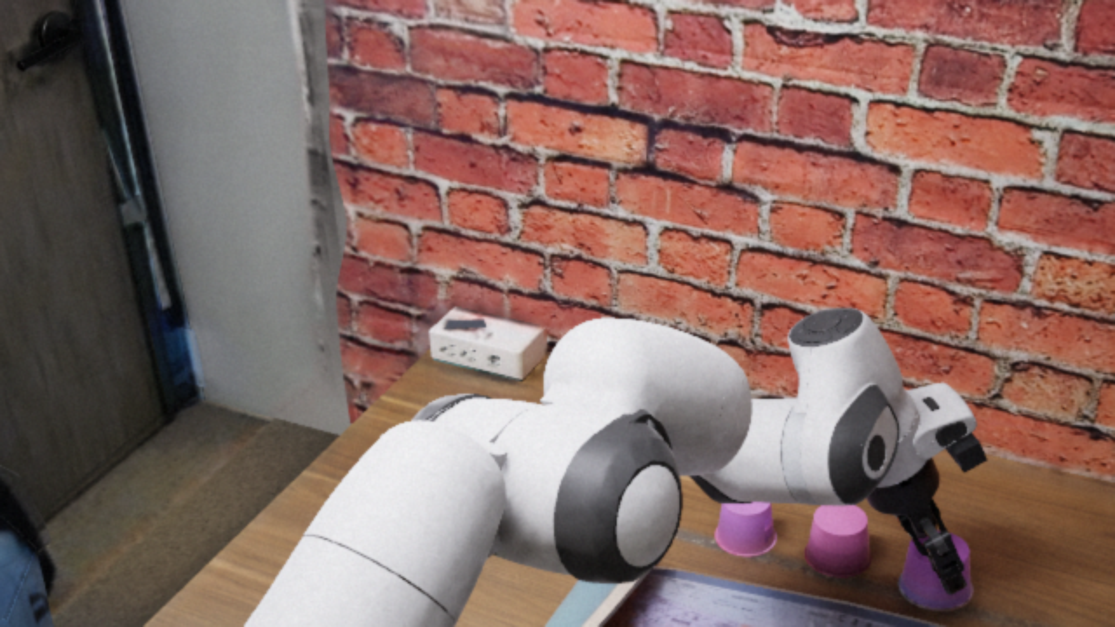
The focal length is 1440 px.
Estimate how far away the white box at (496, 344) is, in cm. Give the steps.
Real span ≈ 15.3 cm
Edge pixels: (431, 329), (545, 356)
Span in pixels = √((545 − 431)² + (356 − 329)²) = 117 px
Distance from the camera = focal length × real span ÷ span in pixels = 1440 × 15.3 ÷ 117 = 188.3 cm
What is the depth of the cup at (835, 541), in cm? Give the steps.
Real span ≈ 6.3 cm
Edge pixels: (808, 541), (869, 541)
Span in pixels = 869 − 808 = 61 px
Distance from the camera = focal length × real span ÷ span in pixels = 1440 × 6.3 ÷ 61 = 148.7 cm
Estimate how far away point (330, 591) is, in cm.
84.1
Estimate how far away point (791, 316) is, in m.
1.713
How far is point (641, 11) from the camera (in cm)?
162.3
